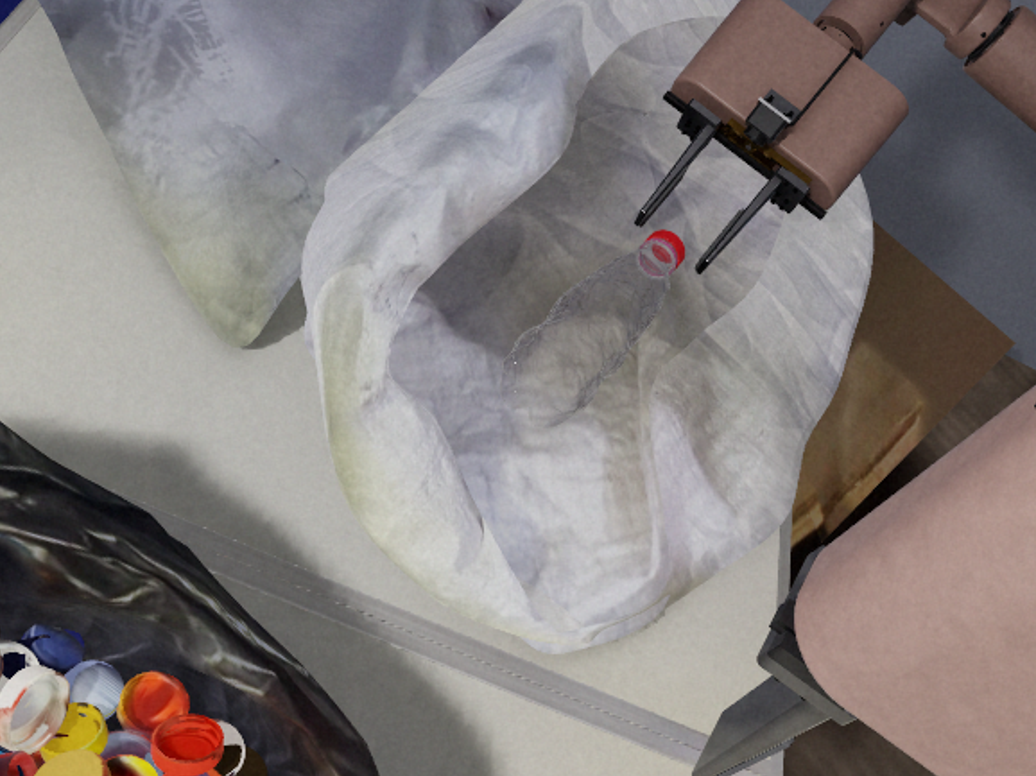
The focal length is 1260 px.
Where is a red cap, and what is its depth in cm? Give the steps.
Position in the image: (178, 751)
Endpoints: (150, 745), (224, 745)
Span in pixels = 224 - 150 = 74 px
Real span ≈ 2.8 cm
Depth = focal length * real span / span in pixels = 1260 * 2.8 / 74 = 47.7 cm
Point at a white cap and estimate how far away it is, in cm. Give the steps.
Position in the image: (8, 715)
Endpoints: (9, 750), (50, 668)
Span in pixels = sqrt((50 - 9)^2 + (750 - 668)^2) = 92 px
Real span ≈ 3.2 cm
Depth = focal length * real span / span in pixels = 1260 * 3.2 / 92 = 43.8 cm
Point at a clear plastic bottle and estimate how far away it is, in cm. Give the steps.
Position in the image: (579, 359)
Endpoints: (559, 299), (626, 356)
Span in pixels = sqrt((626 - 559)^2 + (356 - 299)^2) = 88 px
Real span ≈ 5.8 cm
Depth = focal length * real span / span in pixels = 1260 * 5.8 / 88 = 83.0 cm
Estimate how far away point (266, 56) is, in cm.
80.0
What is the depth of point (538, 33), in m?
0.83
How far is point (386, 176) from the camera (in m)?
0.69
